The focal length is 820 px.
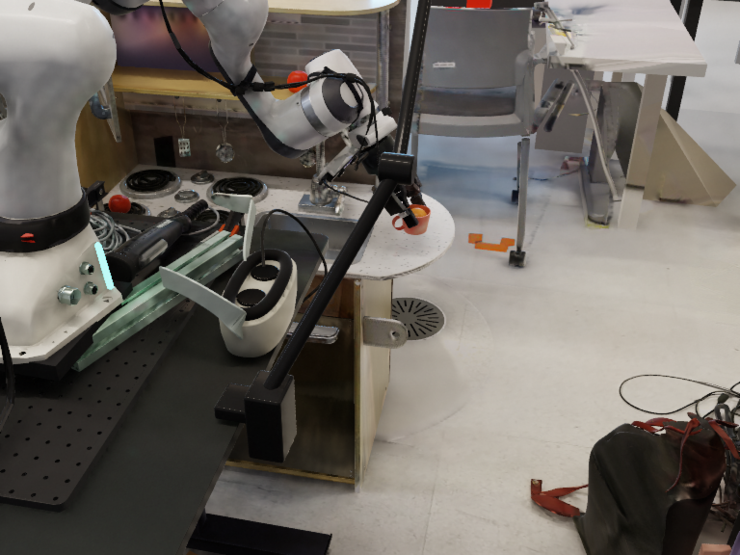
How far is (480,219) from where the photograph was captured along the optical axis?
9.615ft

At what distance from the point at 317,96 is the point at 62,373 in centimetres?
63.8

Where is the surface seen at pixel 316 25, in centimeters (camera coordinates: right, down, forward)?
(-10.9, -51.2, 165.9)

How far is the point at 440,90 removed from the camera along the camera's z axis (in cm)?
246.5

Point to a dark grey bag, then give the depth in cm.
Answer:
[630,501], 149.5 cm

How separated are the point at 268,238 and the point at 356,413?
509 mm

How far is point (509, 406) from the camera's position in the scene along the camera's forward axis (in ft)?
6.790

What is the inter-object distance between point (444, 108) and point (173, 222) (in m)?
1.333

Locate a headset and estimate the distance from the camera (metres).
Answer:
[246, 303], 1.064 metres

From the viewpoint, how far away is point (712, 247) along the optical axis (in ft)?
9.099

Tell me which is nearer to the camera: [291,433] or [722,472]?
[291,433]

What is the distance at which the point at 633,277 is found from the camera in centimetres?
260.0

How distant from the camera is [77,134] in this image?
5.426ft

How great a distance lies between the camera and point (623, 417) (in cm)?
203.7

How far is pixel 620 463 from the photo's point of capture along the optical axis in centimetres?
148.6

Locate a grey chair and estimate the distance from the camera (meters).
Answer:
(456, 64), 2.284 meters

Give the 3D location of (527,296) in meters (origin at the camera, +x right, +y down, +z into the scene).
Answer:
(0.483, 0.058, 2.503)

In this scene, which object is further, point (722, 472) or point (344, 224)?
point (344, 224)

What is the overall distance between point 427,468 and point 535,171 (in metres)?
1.737

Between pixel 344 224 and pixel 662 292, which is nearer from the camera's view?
pixel 344 224
